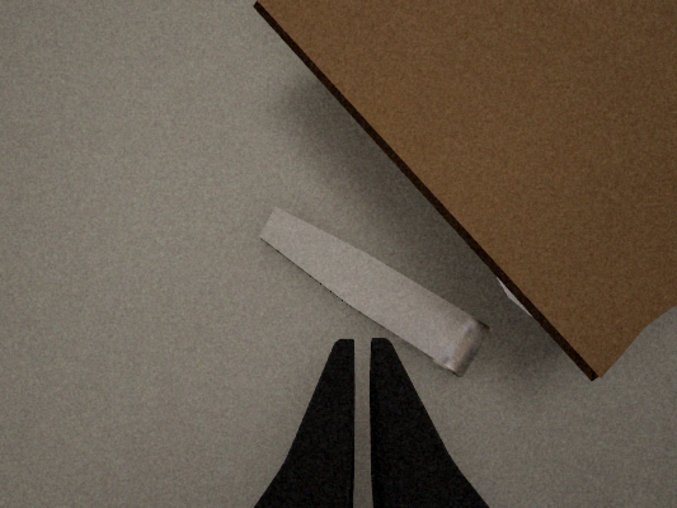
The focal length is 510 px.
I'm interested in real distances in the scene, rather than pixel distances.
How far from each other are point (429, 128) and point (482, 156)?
0.012 meters

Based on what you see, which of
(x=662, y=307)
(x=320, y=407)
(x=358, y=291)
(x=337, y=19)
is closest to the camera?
(x=320, y=407)

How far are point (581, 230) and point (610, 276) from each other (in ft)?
0.033

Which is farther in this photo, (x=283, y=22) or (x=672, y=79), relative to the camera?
(x=283, y=22)

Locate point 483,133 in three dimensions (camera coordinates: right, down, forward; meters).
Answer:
(0.029, -0.024, 0.104)

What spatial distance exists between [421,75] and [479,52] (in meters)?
0.012

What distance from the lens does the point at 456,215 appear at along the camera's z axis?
0.344 ft

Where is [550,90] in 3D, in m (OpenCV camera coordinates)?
(0.042, -0.032, 0.100)

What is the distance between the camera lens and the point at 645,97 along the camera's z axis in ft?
0.309

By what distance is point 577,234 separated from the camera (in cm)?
9.8

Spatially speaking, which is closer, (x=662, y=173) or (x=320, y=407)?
(x=320, y=407)

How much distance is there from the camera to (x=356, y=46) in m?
0.113

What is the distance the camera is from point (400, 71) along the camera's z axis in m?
0.109

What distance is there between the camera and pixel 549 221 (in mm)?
99

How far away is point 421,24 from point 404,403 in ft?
0.258

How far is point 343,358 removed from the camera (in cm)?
8.4

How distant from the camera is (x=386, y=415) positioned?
6.9 cm

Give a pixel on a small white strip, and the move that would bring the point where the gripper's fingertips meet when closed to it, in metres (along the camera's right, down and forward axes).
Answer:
(357, 286), offset (0.001, -0.011, 0.043)
